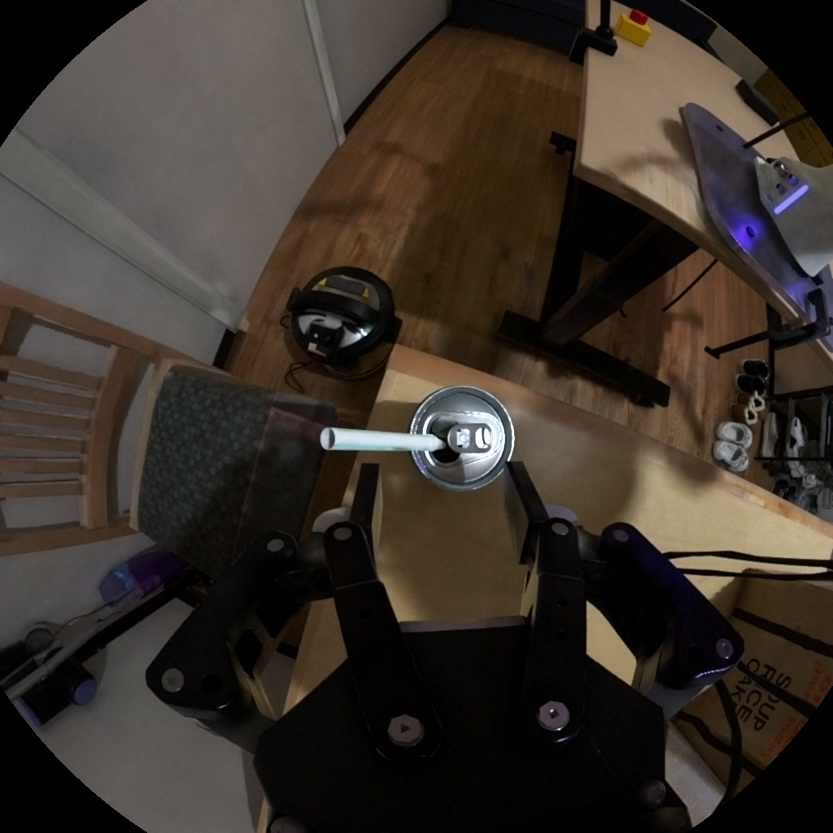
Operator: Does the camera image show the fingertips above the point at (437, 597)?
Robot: Yes
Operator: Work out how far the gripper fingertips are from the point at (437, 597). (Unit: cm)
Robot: 18.2 centimetres
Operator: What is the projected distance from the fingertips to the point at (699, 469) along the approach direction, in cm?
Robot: 11.0 centimetres
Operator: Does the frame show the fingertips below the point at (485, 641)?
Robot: No
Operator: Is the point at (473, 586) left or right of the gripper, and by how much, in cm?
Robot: Right by 3.8 centimetres
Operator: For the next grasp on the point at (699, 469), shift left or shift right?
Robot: Right
